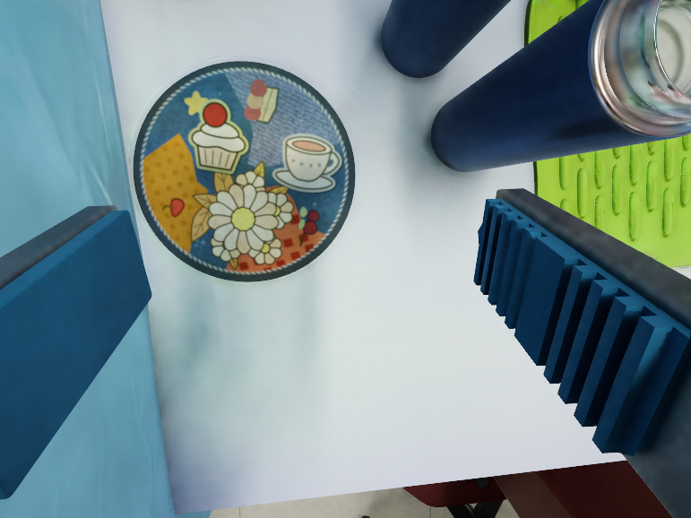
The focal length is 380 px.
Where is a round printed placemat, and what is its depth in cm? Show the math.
Position in the image: (222, 128)
Edge pixels: (164, 92), (323, 250)
Size in the image = √((323 - 164)² + (250 - 92)²) = 224 px
True size ≈ 18.2 cm
Depth = focal length · true size / size in the image = 380 · 18.2 / 224 = 30.9 cm
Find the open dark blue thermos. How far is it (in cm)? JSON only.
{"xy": [645, 36], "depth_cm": 12.0}
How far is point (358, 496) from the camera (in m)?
1.192
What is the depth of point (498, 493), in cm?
84.5
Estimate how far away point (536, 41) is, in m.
0.180
